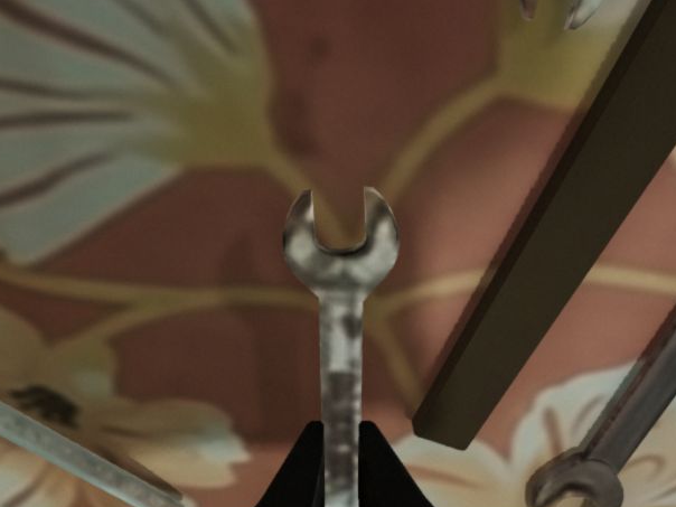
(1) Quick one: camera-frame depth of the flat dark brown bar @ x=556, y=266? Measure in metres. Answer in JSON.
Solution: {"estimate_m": 0.104}
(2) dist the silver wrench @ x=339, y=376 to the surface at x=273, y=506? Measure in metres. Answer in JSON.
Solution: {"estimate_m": 0.031}
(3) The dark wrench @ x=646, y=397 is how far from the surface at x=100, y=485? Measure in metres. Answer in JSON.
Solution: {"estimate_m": 0.120}
